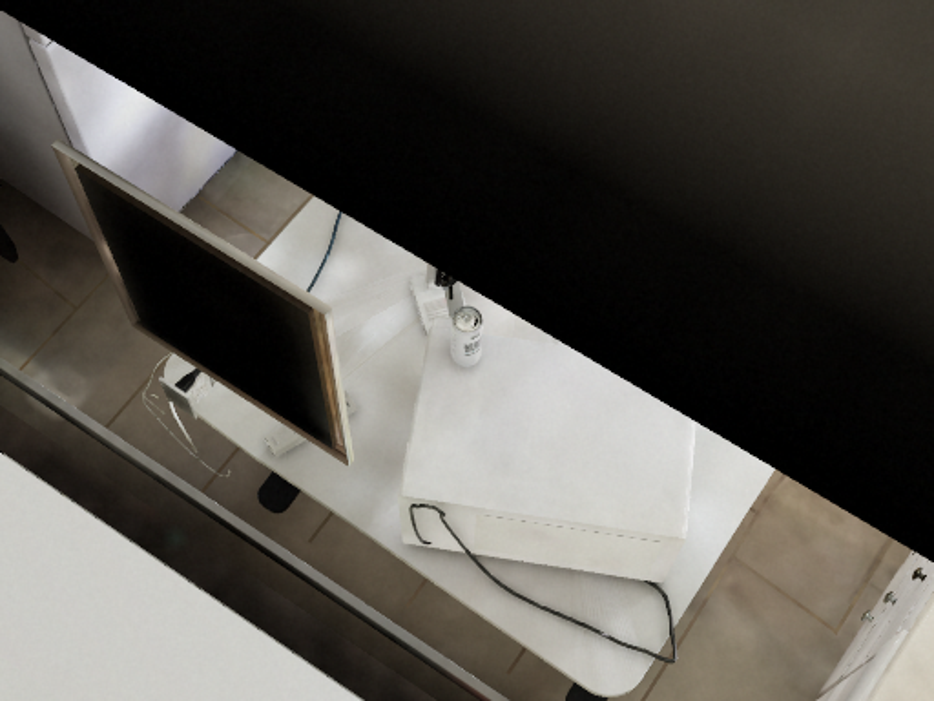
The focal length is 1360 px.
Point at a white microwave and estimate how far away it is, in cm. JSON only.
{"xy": [498, 466], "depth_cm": 251.7}
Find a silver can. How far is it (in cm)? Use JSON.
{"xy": [469, 347], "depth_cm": 251.7}
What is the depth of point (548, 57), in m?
1.08
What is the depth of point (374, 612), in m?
3.38
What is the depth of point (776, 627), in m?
3.47
